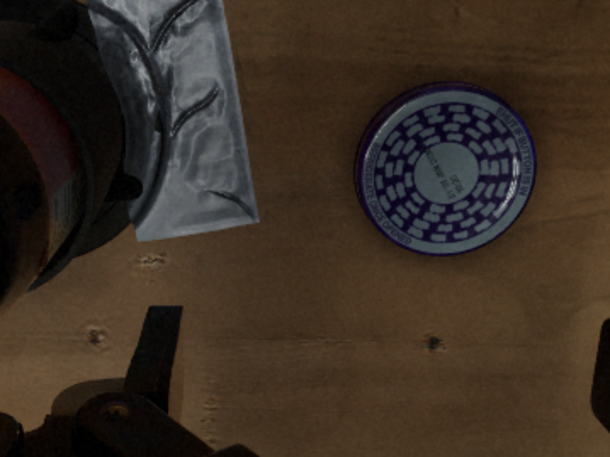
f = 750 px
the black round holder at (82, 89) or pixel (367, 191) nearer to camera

The black round holder at (82, 89)

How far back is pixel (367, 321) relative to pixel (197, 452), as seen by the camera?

211 millimetres

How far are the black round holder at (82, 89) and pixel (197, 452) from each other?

161 millimetres

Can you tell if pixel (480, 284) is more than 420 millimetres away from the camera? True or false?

False

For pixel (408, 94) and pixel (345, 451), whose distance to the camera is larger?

Pixel (345, 451)

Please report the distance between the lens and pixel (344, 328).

312 millimetres

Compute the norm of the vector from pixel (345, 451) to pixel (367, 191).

119 millimetres

